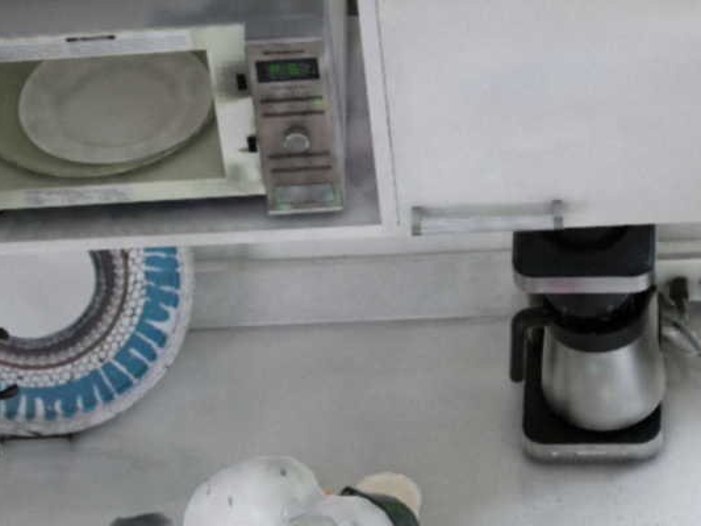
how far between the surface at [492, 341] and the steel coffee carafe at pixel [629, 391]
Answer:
It comes to 0.29 m.
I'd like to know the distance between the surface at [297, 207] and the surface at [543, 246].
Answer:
About 0.36 m apart.
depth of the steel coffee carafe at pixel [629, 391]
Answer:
The camera is 4.14 m from the steel coffee carafe at pixel [629, 391].
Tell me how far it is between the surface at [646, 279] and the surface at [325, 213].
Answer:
Close to 0.42 m.
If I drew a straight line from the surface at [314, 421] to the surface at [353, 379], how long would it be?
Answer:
Around 0.09 m.
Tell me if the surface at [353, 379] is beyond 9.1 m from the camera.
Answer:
No.
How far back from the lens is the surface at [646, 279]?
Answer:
3.97 m from the camera.
